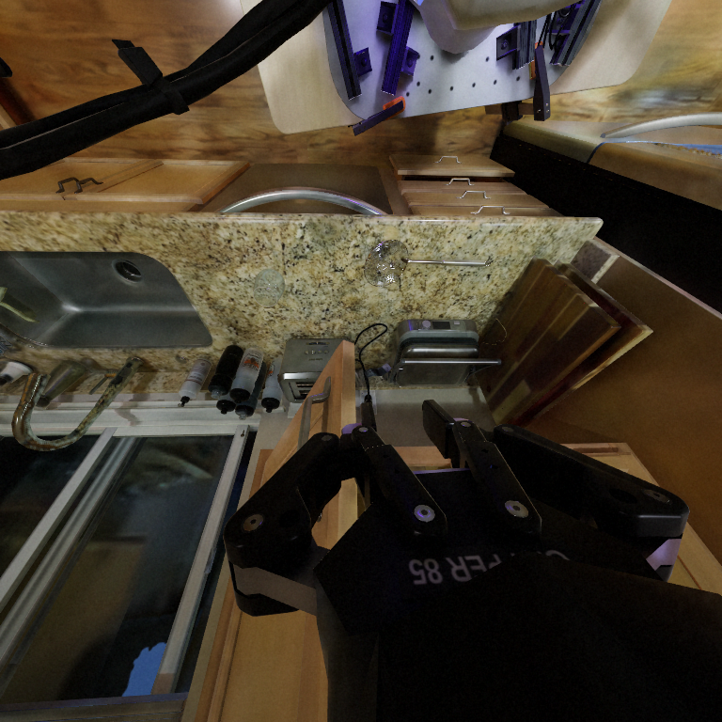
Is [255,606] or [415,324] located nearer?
[255,606]

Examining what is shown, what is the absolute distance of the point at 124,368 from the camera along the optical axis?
95.0cm

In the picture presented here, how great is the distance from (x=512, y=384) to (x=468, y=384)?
26.3 cm

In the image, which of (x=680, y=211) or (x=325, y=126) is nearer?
(x=325, y=126)

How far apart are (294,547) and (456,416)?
1017mm

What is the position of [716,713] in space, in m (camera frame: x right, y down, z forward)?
(0.031, 0.030, 0.020)

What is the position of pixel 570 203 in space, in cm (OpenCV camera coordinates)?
(68.5, -51.6, 77.8)

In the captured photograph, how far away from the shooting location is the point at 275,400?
888 millimetres

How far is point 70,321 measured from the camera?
1.04 metres

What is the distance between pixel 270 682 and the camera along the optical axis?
0.628 feet

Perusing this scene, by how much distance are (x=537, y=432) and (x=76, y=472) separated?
170.4 cm

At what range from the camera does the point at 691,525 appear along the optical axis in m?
0.49

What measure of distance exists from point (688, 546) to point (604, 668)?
796mm

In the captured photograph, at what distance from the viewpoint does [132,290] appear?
3.348 feet

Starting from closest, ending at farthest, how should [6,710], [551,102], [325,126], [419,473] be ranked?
[419,473], [325,126], [6,710], [551,102]

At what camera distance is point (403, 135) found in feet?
3.79

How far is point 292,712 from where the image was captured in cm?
14.8
